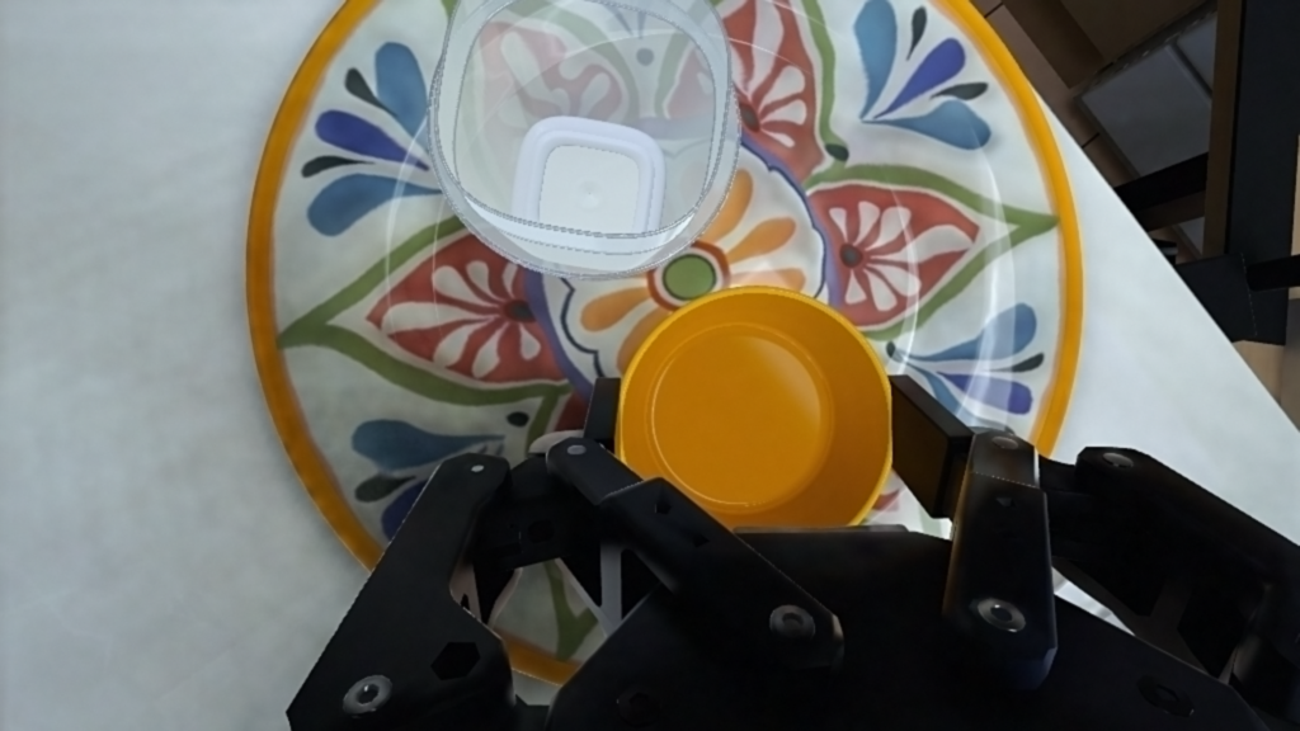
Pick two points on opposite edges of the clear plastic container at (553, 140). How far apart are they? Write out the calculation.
Real size: about 7.2 cm
Edges: (428, 140), (740, 140)
Size in the image = 740 - 428 = 312 px
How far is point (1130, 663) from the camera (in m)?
0.07
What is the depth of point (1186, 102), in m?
1.02
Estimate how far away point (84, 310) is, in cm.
17.5
